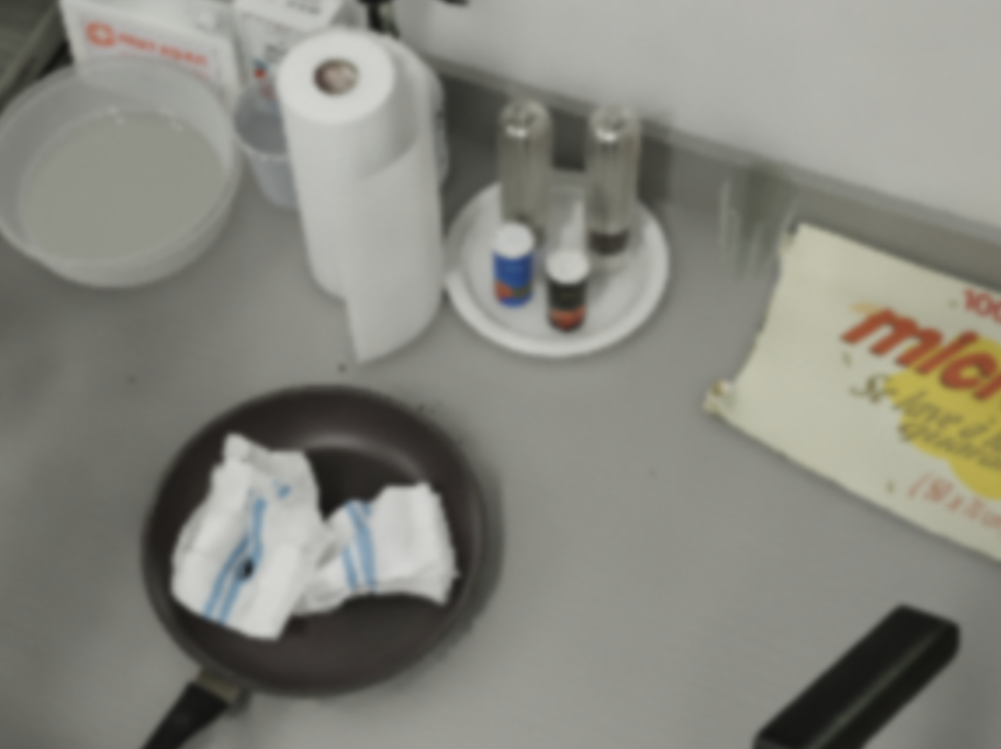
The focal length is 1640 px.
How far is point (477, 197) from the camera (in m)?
1.712
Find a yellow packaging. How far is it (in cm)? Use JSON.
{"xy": [960, 421], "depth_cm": 159.3}
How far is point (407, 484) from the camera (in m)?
1.566
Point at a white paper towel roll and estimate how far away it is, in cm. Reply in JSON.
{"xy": [351, 75], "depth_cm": 147.4}
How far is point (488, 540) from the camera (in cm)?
154.2
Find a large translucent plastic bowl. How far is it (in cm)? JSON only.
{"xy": [96, 148], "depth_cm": 174.7}
